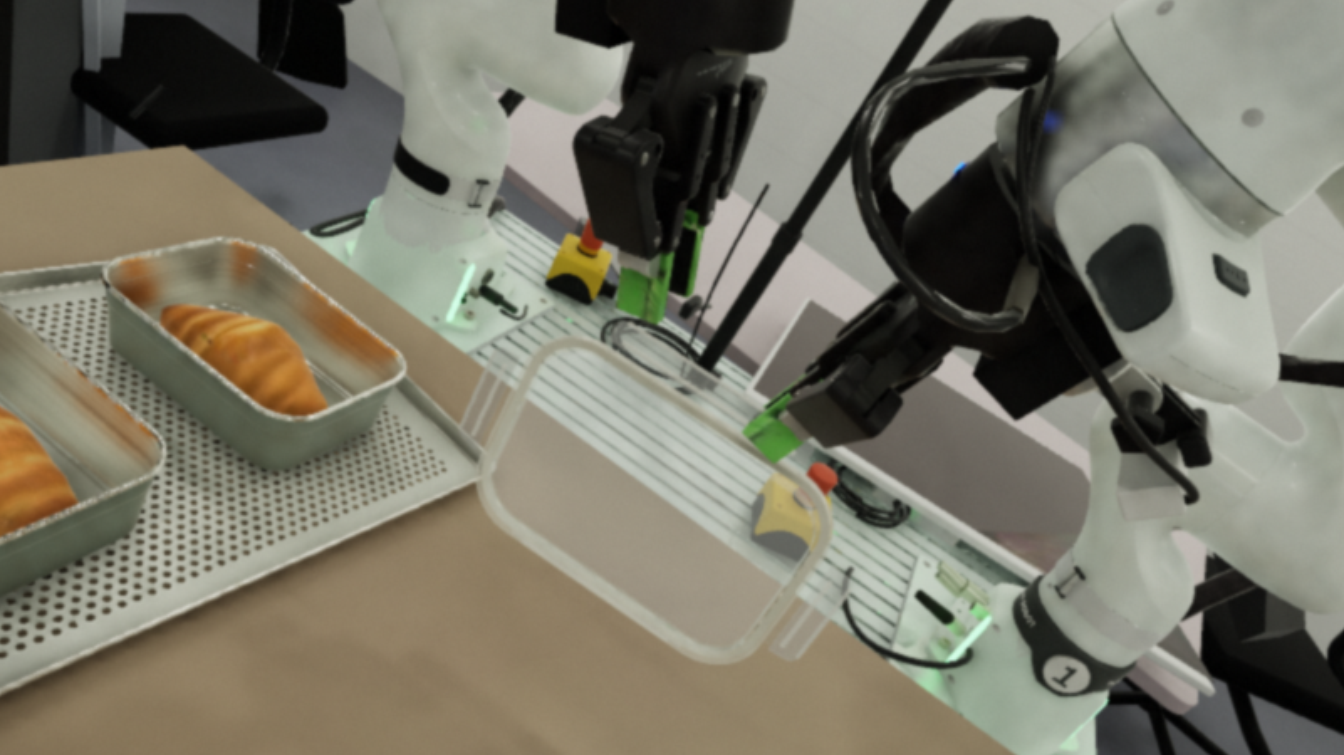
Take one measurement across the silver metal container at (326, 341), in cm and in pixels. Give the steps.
Actual size ~ 19.7 cm
Edge pixels: (129, 255), (359, 434)
Size in pixels = sqrt((359 - 129)**2 + (434 - 255)**2) = 291 px
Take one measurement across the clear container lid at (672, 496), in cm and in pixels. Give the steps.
Actual size ~ 23.2 cm
Edge pixels: (484, 367), (837, 609)
Size in pixels = sqrt((837 - 484)**2 + (609 - 367)**2) = 428 px
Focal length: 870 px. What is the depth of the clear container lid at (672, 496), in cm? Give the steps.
Depth = focal length * actual size / size in pixels = 870 * 23.2 / 428 = 47.2 cm
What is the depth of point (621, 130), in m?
0.324
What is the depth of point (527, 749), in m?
0.521
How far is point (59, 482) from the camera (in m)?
0.477
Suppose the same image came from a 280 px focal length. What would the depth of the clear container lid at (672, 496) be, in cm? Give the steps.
Depth = focal length * actual size / size in pixels = 280 * 23.2 / 428 = 15.2 cm
